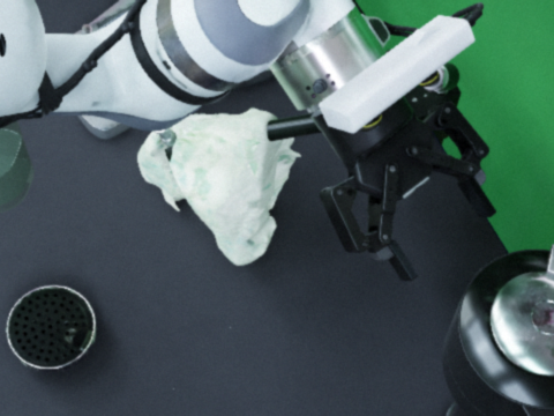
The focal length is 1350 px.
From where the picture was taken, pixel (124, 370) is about 1.38 meters away.
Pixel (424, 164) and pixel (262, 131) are 0.22 meters apart.
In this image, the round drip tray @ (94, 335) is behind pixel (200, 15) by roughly 0.37 meters.
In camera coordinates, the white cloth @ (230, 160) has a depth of 1.31 meters.
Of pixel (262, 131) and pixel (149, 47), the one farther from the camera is pixel (262, 131).
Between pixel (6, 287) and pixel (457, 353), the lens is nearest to pixel (457, 353).
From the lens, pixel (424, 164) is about 1.13 meters away.
